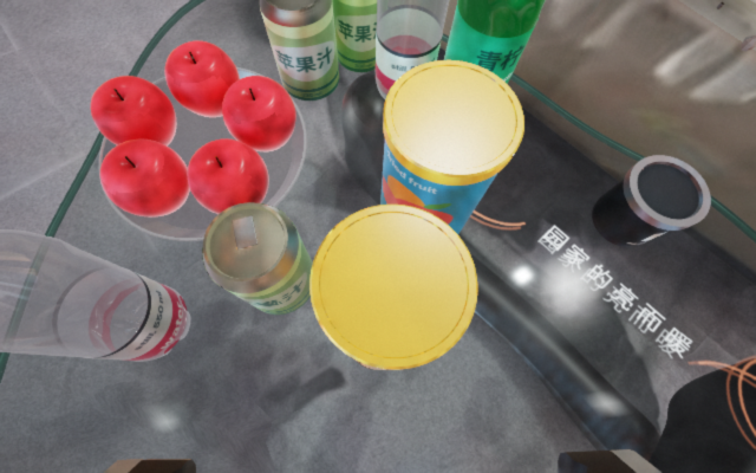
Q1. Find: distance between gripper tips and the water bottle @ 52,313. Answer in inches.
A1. 7.8 inches

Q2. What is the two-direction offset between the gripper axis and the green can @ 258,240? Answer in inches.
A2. 3.1 inches to the left and 2.1 inches up

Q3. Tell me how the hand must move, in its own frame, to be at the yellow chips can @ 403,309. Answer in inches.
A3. 0.5 inches to the right, 1.0 inches up and 2.8 inches forward

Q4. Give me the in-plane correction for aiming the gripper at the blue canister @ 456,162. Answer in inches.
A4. 1.5 inches to the right and 3.6 inches up

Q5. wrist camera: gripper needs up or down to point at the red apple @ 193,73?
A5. Up

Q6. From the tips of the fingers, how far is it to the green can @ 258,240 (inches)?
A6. 7.8 inches

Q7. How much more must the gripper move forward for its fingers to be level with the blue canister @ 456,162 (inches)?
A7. 3.7 inches

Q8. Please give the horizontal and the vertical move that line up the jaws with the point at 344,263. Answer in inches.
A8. 0.5 inches to the left and 1.7 inches up

